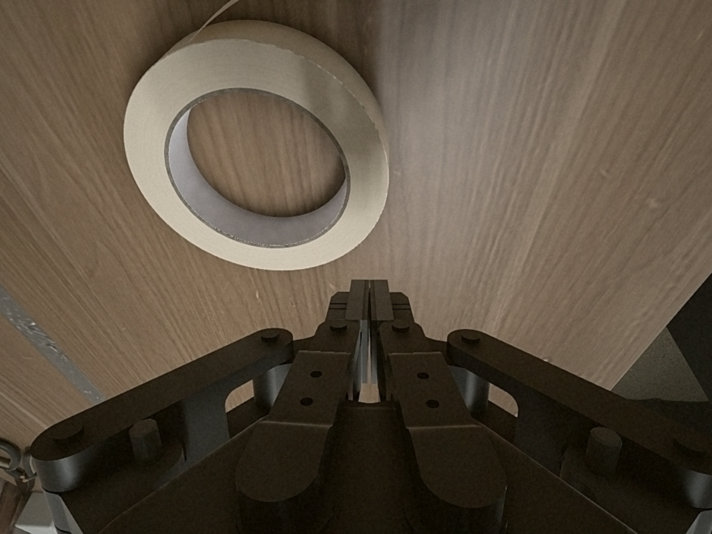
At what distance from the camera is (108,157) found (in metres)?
0.210

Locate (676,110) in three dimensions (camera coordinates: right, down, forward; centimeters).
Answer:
(13.7, -6.7, 18.0)

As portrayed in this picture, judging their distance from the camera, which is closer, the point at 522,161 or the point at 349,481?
the point at 349,481

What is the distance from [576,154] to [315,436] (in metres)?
0.188

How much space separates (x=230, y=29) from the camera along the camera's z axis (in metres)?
0.154

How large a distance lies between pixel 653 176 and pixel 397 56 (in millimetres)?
137

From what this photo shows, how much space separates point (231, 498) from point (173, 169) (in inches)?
6.33

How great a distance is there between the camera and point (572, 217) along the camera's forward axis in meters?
0.222

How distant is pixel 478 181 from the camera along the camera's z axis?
0.209m

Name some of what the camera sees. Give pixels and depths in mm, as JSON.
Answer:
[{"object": "cream masking tape", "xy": [208, 213], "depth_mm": 210}, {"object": "black scissors", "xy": [27, 484], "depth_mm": 605}]

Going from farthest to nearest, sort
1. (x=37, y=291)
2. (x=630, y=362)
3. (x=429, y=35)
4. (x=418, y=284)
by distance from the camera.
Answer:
1. (x=630, y=362)
2. (x=37, y=291)
3. (x=418, y=284)
4. (x=429, y=35)

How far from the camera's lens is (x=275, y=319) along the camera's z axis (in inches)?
11.78

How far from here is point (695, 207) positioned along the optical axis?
0.702 ft

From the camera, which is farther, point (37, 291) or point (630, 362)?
point (630, 362)

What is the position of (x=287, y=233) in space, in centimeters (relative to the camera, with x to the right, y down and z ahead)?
(-3.7, -1.7, 22.1)

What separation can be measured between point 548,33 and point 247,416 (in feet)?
0.567

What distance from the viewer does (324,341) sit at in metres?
0.110

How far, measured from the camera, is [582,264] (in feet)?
0.807
